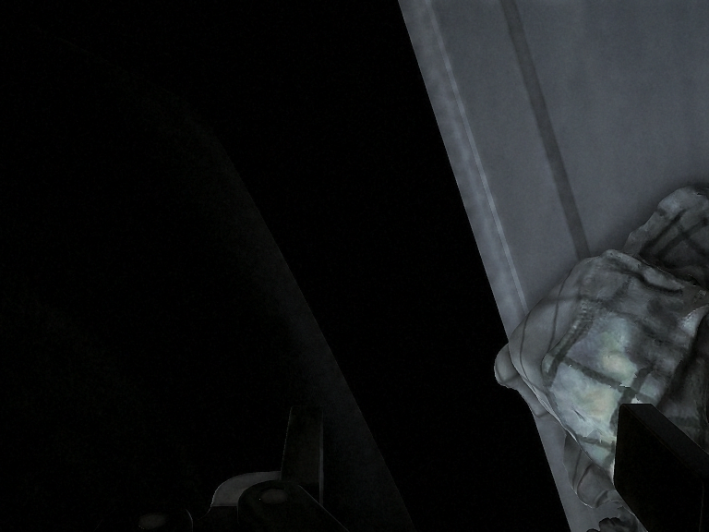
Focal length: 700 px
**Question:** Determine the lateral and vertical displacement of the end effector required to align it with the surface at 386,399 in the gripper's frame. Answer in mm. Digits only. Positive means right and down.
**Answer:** 14, 163

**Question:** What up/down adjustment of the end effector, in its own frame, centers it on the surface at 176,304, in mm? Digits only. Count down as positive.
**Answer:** 13

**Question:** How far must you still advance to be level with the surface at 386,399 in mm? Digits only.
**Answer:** 419

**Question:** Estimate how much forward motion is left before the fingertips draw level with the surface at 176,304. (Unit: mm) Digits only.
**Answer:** 175

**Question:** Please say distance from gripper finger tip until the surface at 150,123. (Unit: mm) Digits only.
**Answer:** 312

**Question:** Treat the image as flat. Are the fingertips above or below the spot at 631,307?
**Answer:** below

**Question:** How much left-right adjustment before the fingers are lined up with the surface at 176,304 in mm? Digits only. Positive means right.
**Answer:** -107

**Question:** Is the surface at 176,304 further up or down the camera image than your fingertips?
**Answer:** up

